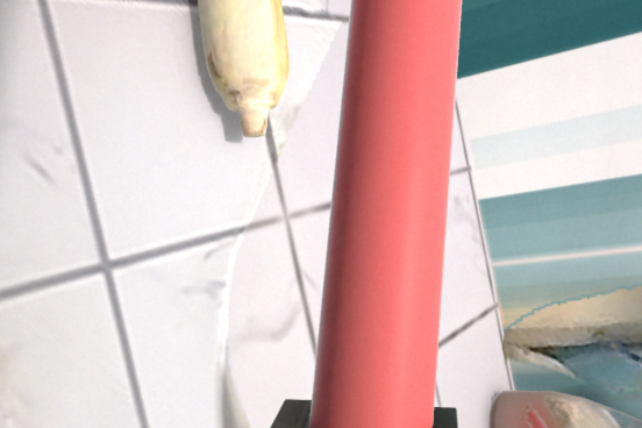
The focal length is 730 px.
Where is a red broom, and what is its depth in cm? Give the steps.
Location: (399, 179)
Edge pixels: (330, 215), (446, 227)
Apparent size = √((446 − 330)² + (227 − 215)²) = 117 px
Real size ≈ 2.4 cm
Distance from the camera = focal length × real size ÷ apparent size = 730 × 2.4 ÷ 117 = 15.0 cm
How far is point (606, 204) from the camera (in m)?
0.715
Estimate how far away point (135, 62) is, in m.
0.422
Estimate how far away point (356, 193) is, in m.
0.145
